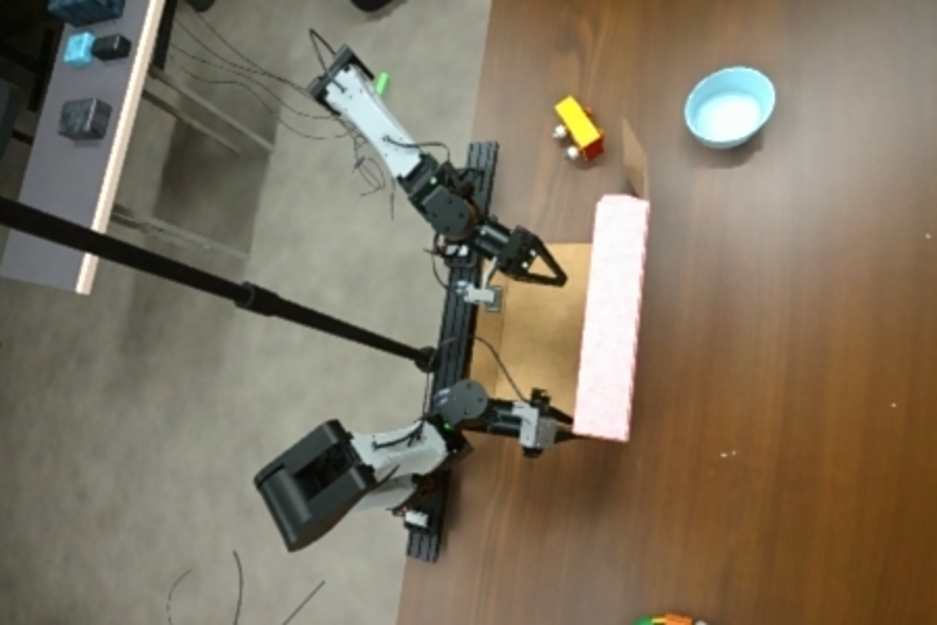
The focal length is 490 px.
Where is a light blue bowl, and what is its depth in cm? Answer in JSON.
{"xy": [715, 115], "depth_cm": 80.7}
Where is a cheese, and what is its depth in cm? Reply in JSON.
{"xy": [586, 130], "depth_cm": 85.3}
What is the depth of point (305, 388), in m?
2.082
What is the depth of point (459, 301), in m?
0.951
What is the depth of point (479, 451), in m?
0.902
